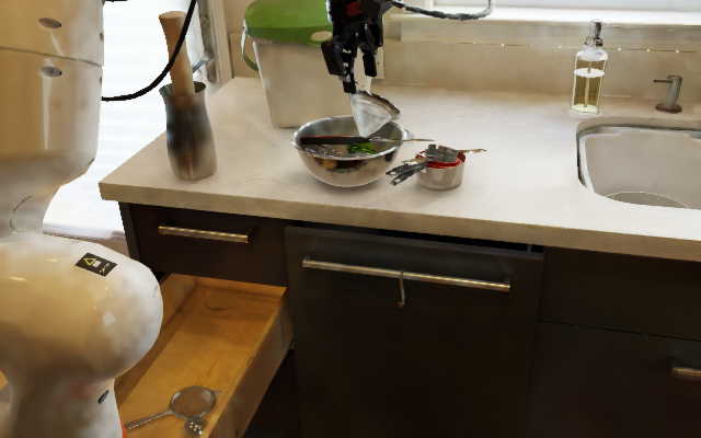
The depth of the glass soap dispenser at (584,89) is 1.4m.
Between point (586,317) and point (556,81), the greater distance from the camera belongs to point (556,81).
The estimated depth of the silver cup at (183,141) from the camera is 1.2m.
Measured from the camera, the conical strainer at (365,118) is 1.2m away.
By my estimate, point (555,78) is 1.6m from the camera.
